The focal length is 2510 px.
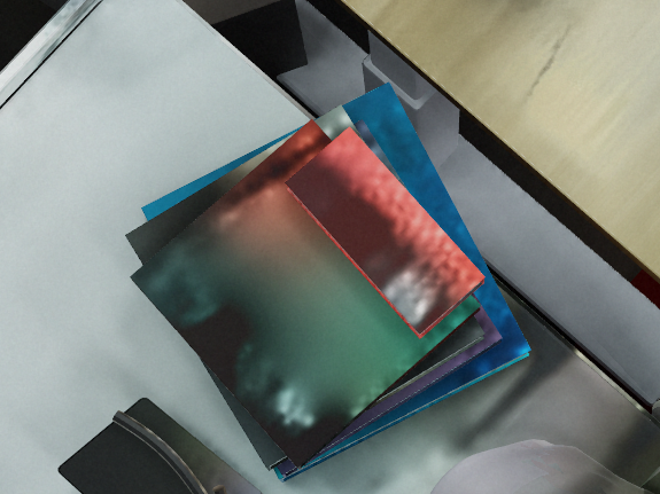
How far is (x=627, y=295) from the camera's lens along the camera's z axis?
102.93 inches

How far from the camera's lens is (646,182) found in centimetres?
186.3

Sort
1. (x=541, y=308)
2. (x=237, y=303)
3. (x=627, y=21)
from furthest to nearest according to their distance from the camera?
(x=541, y=308)
(x=627, y=21)
(x=237, y=303)

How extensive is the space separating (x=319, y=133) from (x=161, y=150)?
0.552 ft

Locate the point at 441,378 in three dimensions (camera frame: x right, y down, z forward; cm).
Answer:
(8.0, 9.5, 181.3)

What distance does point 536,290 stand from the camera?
8.593 ft

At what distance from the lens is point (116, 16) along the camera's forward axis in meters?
1.905

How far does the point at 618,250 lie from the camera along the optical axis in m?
2.653

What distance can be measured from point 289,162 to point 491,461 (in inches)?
10.08

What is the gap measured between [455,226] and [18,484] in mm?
373

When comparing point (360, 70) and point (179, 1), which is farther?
point (360, 70)

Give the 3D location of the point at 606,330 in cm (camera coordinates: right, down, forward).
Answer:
(28.8, 8.7, 260.9)

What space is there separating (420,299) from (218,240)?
151mm

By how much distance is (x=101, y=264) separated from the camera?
1875mm

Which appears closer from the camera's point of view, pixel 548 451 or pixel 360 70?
pixel 548 451

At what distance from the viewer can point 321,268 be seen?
1.753 metres

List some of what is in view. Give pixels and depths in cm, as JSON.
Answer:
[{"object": "red book", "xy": [416, 277], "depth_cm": 172.2}]

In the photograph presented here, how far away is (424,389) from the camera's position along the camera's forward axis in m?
1.812
